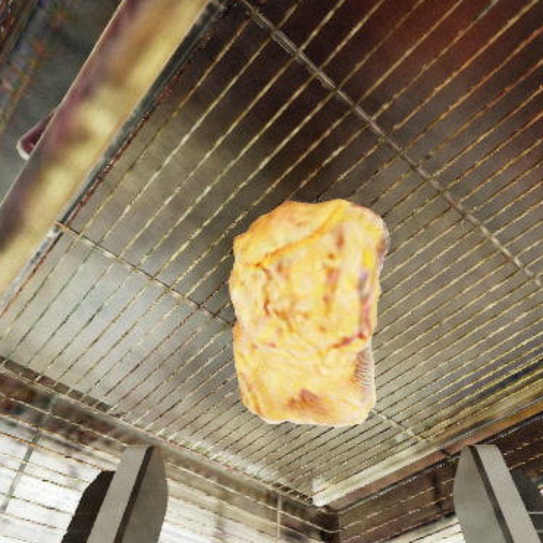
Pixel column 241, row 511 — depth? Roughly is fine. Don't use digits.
Twenty-nine centimetres
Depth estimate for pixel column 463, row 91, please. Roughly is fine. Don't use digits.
Sixteen centimetres
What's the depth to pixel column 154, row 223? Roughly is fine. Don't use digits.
Twenty centimetres
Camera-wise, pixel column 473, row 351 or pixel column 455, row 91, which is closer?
Pixel column 455, row 91
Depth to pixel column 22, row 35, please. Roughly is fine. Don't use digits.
Sixteen centimetres
